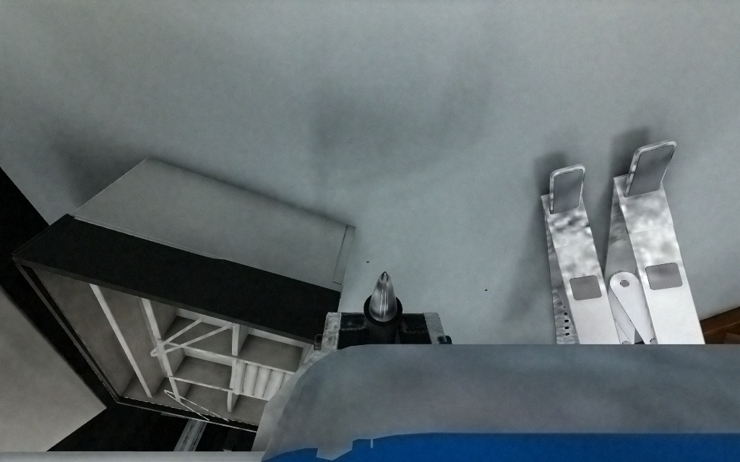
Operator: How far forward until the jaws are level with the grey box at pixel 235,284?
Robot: Looks like 2.6 in.
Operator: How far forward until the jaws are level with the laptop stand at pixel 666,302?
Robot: Looks like 2.7 in.
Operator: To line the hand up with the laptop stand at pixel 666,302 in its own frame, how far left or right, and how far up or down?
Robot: Aligning the claw with the laptop stand at pixel 666,302 in the end effector's frame takes 7.6 in to the right and 2.2 in down.
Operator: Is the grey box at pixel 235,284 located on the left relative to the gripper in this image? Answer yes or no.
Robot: yes
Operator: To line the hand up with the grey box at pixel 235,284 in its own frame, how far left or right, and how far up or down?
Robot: The gripper should go 3.4 in to the left and 1.4 in down.
